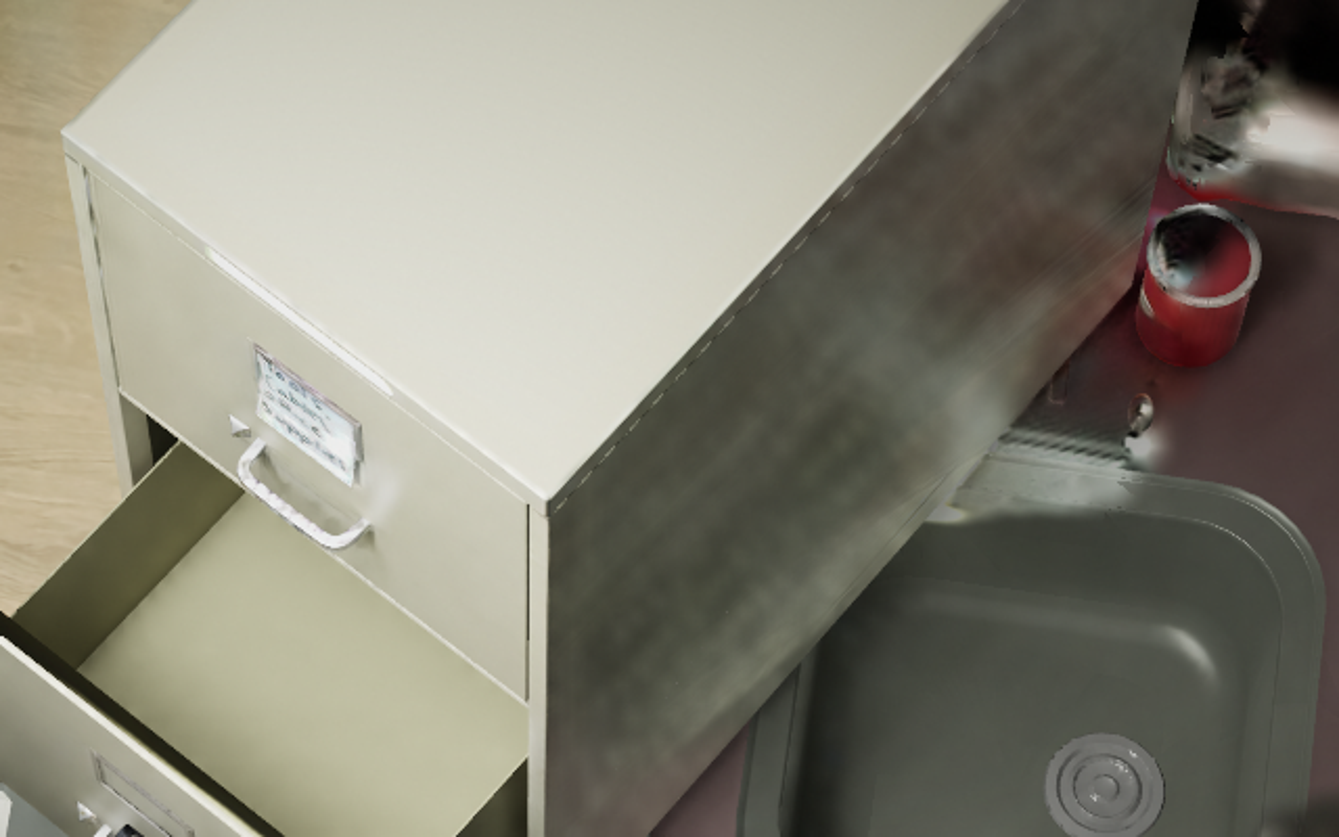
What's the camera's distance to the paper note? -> 3.16 m.
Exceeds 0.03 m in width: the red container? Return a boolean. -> True
